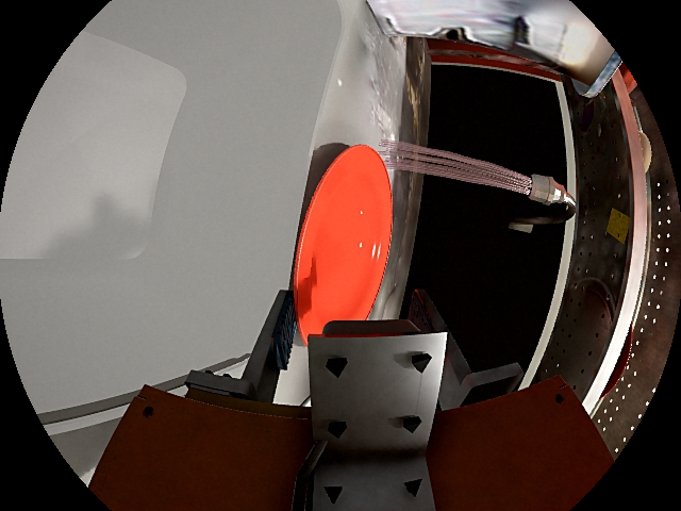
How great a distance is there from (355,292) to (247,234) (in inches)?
5.36

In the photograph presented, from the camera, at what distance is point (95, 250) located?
16.5 cm

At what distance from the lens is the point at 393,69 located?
0.869 ft

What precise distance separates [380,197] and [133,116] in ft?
1.032

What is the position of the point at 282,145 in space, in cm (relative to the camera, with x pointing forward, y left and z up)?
(15.6, 4.2, 8.0)

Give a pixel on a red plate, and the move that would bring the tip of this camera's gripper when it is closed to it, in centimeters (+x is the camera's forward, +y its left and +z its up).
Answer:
(329,289), offset (6.1, 1.7, 0.3)

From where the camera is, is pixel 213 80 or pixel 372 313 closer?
pixel 213 80

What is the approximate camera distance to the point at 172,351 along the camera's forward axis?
0.112 metres

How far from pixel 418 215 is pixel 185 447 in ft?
2.158

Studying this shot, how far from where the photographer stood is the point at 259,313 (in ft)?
0.524

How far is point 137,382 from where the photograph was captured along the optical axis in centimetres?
7.4

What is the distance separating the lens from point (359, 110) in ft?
0.661

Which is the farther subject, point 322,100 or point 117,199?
point 117,199

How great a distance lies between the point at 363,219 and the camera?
241mm

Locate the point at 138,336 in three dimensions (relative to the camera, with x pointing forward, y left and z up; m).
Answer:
(0.109, 0.133, -0.054)

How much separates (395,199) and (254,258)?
272 mm

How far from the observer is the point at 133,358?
89 mm

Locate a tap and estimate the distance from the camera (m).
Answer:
(550, 191), 0.195 m

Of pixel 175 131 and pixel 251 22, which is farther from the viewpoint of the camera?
pixel 175 131
